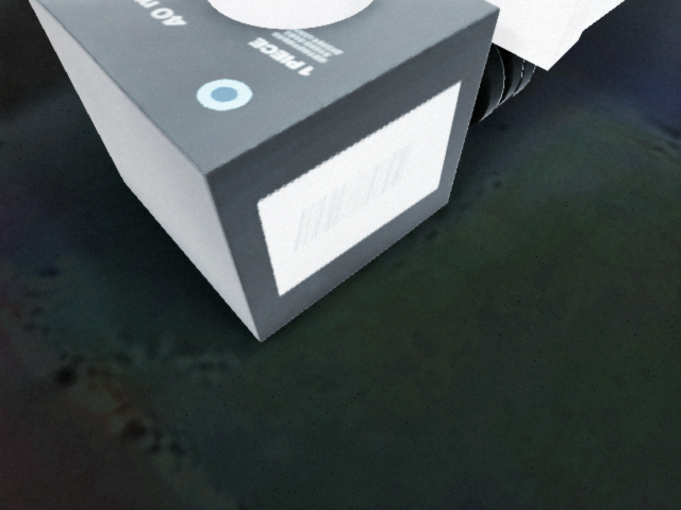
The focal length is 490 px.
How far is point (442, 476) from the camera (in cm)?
15.1
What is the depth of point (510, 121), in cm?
24.3
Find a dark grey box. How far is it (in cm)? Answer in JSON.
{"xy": [288, 204], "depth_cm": 13.2}
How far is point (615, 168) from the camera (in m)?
0.225
